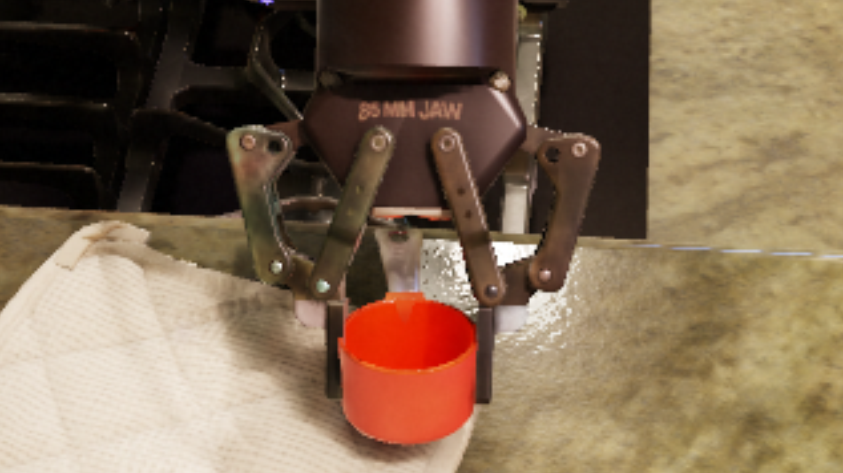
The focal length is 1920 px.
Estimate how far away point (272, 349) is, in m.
0.771
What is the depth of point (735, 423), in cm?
76.1
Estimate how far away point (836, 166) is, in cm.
110.8
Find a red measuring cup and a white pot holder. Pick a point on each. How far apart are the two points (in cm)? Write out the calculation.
Red measuring cup: pixel (402, 341), depth ≈ 75.3 cm
White pot holder: pixel (91, 421), depth ≈ 74.7 cm
Gap across the image ≈ 12.5 cm
Depth gap = 75.3 - 74.7 = 0.6 cm
Straight-line distance = sqrt(gap across the image^2 + depth gap^2) = sqrt(12.5^2 + 0.6^2) = 12.5 cm
